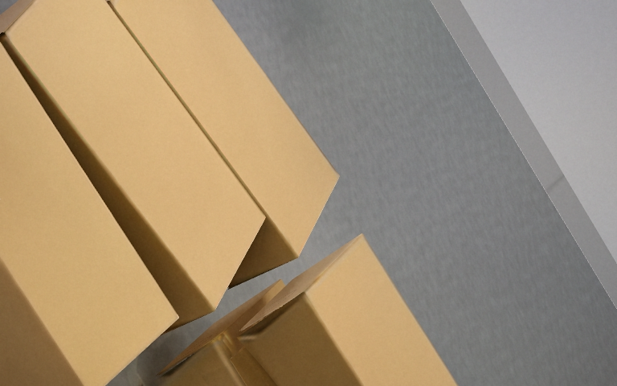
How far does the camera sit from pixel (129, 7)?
101.2 cm
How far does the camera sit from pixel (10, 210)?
84.9 cm
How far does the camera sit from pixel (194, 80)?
103.0 cm
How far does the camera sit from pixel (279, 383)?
103.7 cm
